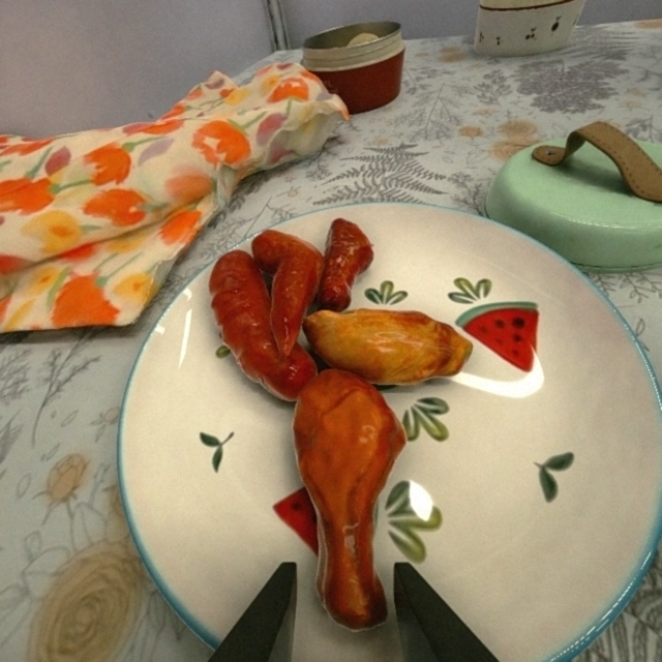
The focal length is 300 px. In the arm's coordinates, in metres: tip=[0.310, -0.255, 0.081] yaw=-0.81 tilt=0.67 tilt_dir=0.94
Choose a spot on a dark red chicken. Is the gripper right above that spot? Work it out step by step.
Dark red chicken: at (351, 261)
Spot straight below the gripper: (349, 577)
Error right in the picture ≈ 0.007 m
Error up in the picture ≈ 0.127 m
Picture right, in the arm's axes = (cos(yaw), sin(yaw)) = (cos(-0.81), sin(-0.81)) = (0.689, -0.724)
Picture up, in the arm's axes = (-sin(yaw), cos(yaw)) = (0.724, 0.689)
Move = error right · picture right + error up · picture up = 0.007 · (0.689, -0.724) + 0.127 · (0.724, 0.689) = (0.097, 0.082) m
Goal = tip + move = (0.310, -0.255) + (0.097, 0.082) = (0.407, -0.173) m
Distance to move = √(0.097² + 0.082²) = 0.127 m
Lined up (within 0.02 m)? 0.127 ≥ 0.02, so no
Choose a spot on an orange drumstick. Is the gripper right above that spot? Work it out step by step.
Orange drumstick: at (355, 442)
Spot straight below the gripper: (349, 577)
Error right in the picture ≈ 0.006 m
Error up in the picture ≈ 0.033 m
Picture right, in the arm's axes = (cos(yaw), sin(yaw)) = (cos(-0.81), sin(-0.81)) = (0.689, -0.724)
Picture up, in the arm's axes = (-sin(yaw), cos(yaw)) = (0.724, 0.689)
Move = error right · picture right + error up · picture up = 0.006 · (0.689, -0.724) + 0.033 · (0.724, 0.689) = (0.028, 0.018) m
Goal = tip + move = (0.310, -0.255) + (0.028, 0.018) = (0.338, -0.237) m
Distance to move = √(0.028² + 0.018²) = 0.033 m
Lined up (within 0.02 m)? 0.033 ≥ 0.02, so no
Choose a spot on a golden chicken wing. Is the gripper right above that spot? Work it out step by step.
Golden chicken wing: at (369, 343)
Spot straight below the gripper: (349, 577)
Error right in the picture ≈ 0.013 m
Error up in the picture ≈ 0.070 m
Picture right, in the arm's axes = (cos(yaw), sin(yaw)) = (cos(-0.81), sin(-0.81)) = (0.689, -0.724)
Picture up, in the arm's axes = (-sin(yaw), cos(yaw)) = (0.724, 0.689)
Move = error right · picture right + error up · picture up = 0.013 · (0.689, -0.724) + 0.070 · (0.724, 0.689) = (0.060, 0.039) m
Goal = tip + move = (0.310, -0.255) + (0.060, 0.039) = (0.370, -0.216) m
Distance to move = √(0.060² + 0.039²) = 0.072 m
Lined up (within 0.02 m)? 0.072 ≥ 0.02, so no
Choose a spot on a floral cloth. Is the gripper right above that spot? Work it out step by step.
Floral cloth: at (90, 231)
Spot straight below the gripper: (349, 577)
Error right in the picture ≈ -0.177 m
Error up in the picture ≈ 0.190 m
Picture right, in the arm's axes = (cos(yaw), sin(yaw)) = (cos(-0.81), sin(-0.81)) = (0.689, -0.724)
Picture up, in the arm's axes = (-sin(yaw), cos(yaw)) = (0.724, 0.689)
Move = error right · picture right + error up · picture up = -0.177 · (0.689, -0.724) + 0.190 · (0.724, 0.689) = (0.016, 0.259) m
Goal = tip + move = (0.310, -0.255) + (0.016, 0.259) = (0.326, 0.004) m
Distance to move = √(0.016² + 0.259²) = 0.259 m
Lined up (within 0.02 m)? 0.259 ≥ 0.02, so no
